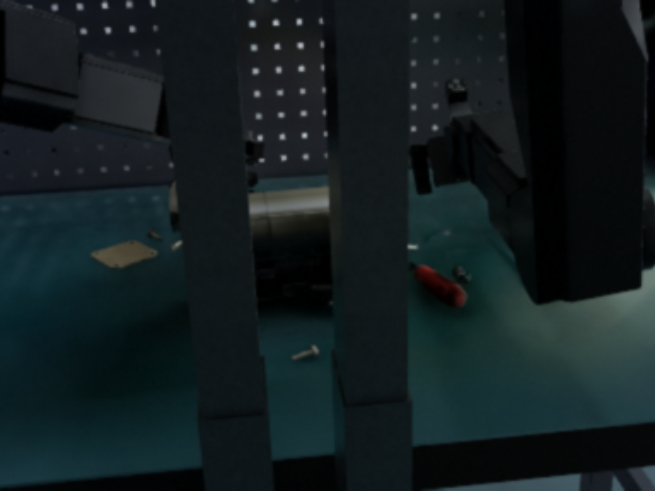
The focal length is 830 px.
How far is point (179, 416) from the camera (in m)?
0.765
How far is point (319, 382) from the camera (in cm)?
81.2
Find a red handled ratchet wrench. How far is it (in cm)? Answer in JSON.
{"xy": [425, 278], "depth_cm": 97.4}
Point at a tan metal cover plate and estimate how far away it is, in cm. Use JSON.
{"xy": [135, 251], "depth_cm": 112.2}
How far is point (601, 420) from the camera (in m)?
0.742
